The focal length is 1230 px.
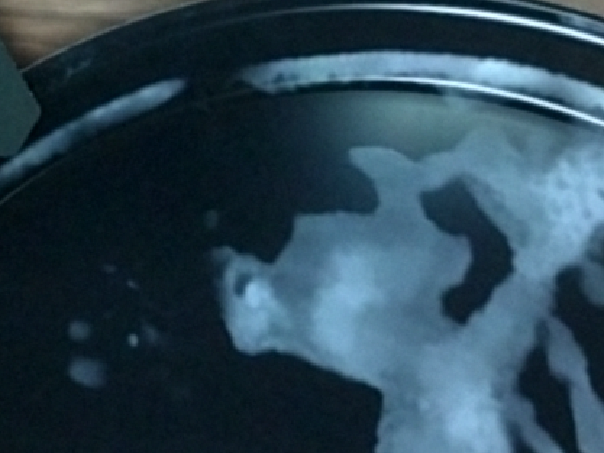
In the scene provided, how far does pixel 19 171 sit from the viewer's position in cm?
33.0

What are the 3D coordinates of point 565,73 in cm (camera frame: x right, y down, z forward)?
(7.5, -4.4, 36.1)

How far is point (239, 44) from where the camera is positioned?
0.35m

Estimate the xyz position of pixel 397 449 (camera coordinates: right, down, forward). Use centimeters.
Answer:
(2.4, 5.6, 32.1)

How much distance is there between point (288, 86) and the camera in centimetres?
35.7

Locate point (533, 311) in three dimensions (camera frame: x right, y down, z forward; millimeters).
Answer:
(61, 23, 341)

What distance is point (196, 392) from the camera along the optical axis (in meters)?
0.32

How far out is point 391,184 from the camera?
1.149 feet

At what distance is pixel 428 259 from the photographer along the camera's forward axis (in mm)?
343

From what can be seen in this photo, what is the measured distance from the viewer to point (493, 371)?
0.33 m

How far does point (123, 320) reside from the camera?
32.3cm

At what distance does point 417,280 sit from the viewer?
34.0 centimetres
